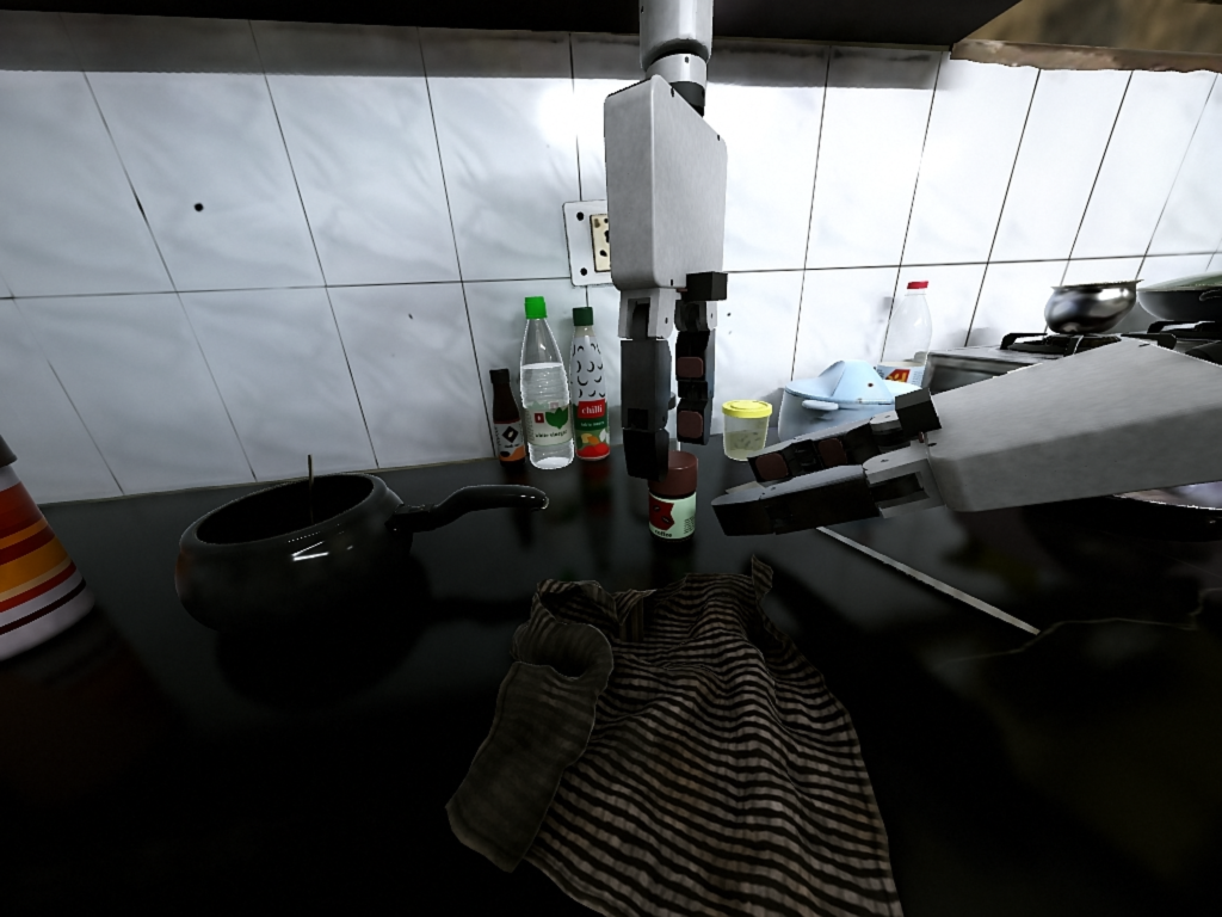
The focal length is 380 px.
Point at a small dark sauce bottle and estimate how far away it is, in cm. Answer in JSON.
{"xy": [512, 425], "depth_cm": 64.6}
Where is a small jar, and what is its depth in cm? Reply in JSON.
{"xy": [678, 530], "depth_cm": 41.8}
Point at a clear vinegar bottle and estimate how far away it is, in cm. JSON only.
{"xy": [539, 340], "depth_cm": 59.0}
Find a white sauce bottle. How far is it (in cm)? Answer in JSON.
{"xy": [596, 412], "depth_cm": 65.2}
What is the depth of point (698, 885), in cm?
17.4
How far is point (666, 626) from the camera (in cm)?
32.2
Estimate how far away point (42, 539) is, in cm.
34.1
